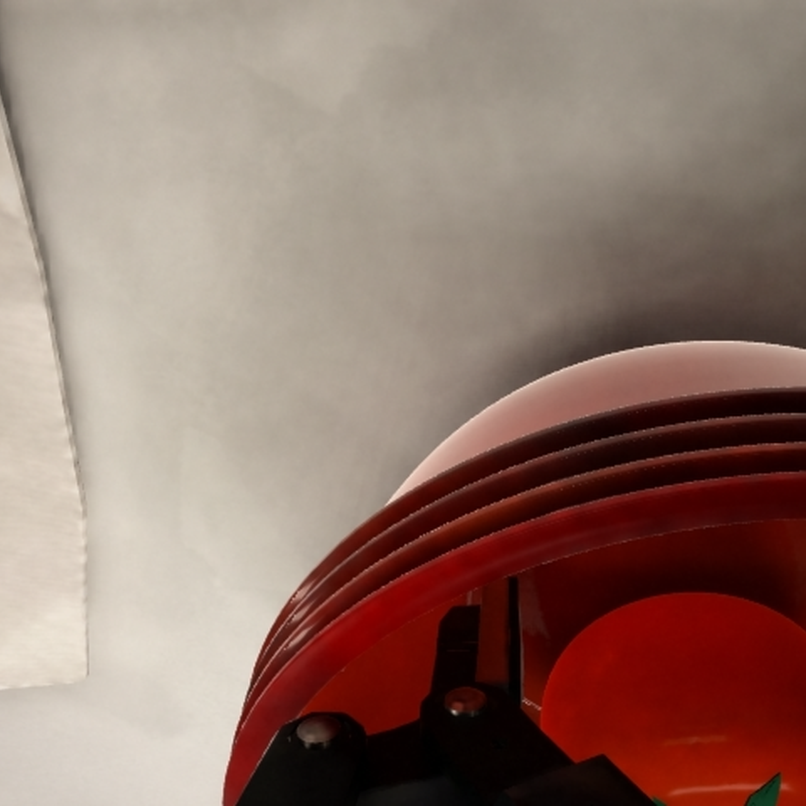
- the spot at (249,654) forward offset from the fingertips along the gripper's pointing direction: 1.9 in
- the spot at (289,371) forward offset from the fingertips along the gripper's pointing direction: 0.6 in
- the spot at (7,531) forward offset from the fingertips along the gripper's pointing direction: 1.0 in
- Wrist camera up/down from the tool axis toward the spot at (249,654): down
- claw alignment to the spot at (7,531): left 5.7 in and up 0.0 in
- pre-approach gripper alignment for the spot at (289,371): left 3.1 in and up 1.6 in
